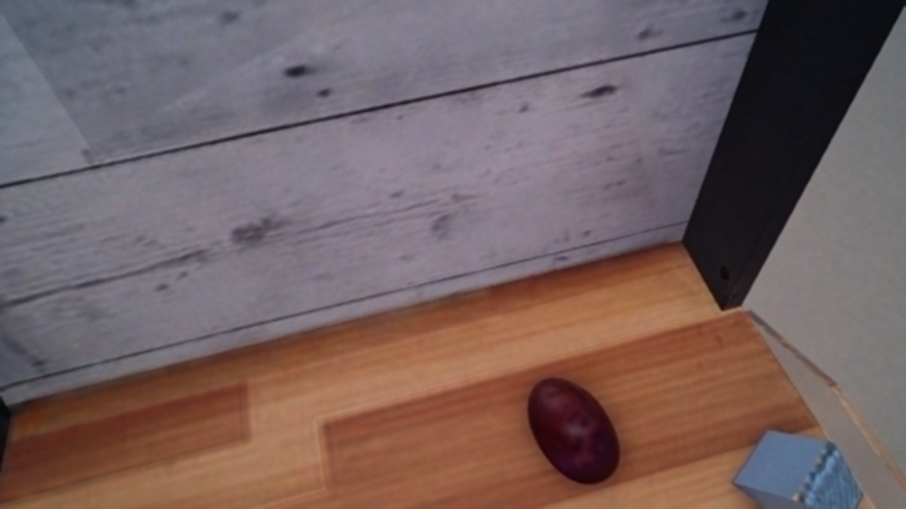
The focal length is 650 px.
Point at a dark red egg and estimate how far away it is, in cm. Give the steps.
Pixel: (566, 416)
Endpoints: (540, 380), (605, 479)
Span in pixels = sqrt((605 - 540)^2 + (479 - 380)^2) = 118 px
Physical span: about 4.7 cm
Distance = focal length * physical span / span in pixels = 650 * 4.7 / 118 = 25.9 cm
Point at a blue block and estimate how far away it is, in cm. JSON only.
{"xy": [777, 481], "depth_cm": 24.4}
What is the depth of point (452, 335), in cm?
30.6
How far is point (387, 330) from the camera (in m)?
0.31
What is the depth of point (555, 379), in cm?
27.9
